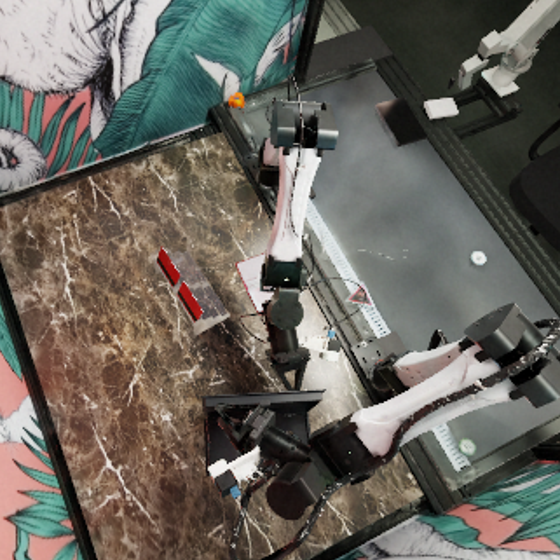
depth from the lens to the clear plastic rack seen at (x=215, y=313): 78.2 cm
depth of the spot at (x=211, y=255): 87.8 cm
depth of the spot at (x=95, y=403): 64.5 cm
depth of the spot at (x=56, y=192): 86.4 cm
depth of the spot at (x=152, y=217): 89.1 cm
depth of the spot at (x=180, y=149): 100.6 cm
